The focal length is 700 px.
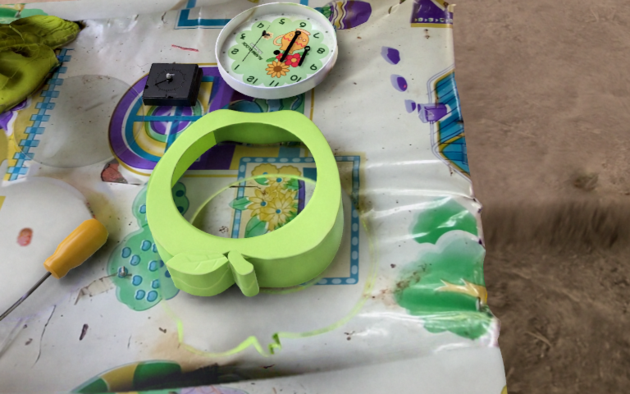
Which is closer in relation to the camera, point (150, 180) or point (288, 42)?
point (150, 180)

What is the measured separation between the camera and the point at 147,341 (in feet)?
1.746

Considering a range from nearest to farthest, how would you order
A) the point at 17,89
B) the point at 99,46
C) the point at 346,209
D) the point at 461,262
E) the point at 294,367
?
the point at 294,367, the point at 461,262, the point at 346,209, the point at 17,89, the point at 99,46

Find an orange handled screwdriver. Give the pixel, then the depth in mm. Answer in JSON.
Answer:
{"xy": [56, 264], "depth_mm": 550}

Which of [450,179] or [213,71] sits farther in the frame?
[213,71]

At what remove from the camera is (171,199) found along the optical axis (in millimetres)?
559

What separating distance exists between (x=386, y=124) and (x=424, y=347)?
0.733 ft

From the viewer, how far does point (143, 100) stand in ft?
2.216

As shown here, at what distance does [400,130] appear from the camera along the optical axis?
64.3 cm

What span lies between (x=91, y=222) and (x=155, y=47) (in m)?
0.240

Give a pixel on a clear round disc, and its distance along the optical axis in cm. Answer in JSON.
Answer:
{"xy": [84, 114], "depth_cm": 67.6}

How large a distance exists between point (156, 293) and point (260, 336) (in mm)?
94

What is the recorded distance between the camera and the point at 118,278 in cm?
56.8

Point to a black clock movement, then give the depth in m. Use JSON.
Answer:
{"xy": [172, 88], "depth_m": 0.677}

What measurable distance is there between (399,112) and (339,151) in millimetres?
72

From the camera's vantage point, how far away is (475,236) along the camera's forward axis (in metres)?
0.566

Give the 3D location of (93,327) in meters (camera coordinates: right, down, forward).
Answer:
(-0.171, 0.100, 0.541)

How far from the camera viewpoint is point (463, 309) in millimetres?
528

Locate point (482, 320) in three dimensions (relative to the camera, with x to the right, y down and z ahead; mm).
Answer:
(124, 92, 521)

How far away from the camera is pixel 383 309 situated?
535 mm
